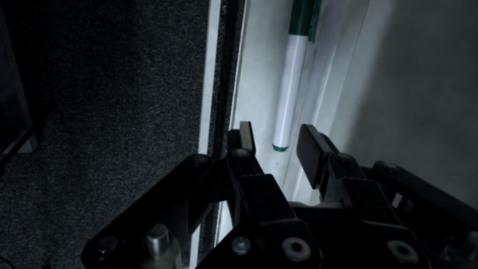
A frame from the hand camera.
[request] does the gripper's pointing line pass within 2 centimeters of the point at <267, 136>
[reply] No.
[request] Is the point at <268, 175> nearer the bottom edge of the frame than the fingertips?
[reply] Yes.
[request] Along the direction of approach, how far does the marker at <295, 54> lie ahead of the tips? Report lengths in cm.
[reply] 7.7 centimeters.
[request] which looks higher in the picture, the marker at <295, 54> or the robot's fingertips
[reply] The marker at <295, 54>.
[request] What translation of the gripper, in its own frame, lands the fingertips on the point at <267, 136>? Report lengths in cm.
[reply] Right: 1.0 centimeters; down: 4.2 centimeters; forward: 8.9 centimeters.
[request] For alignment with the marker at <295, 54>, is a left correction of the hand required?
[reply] No.
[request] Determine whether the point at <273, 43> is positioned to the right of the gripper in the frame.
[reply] Yes.
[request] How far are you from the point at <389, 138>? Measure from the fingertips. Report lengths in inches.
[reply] 17.0 inches.
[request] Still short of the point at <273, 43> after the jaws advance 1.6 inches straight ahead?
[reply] Yes.
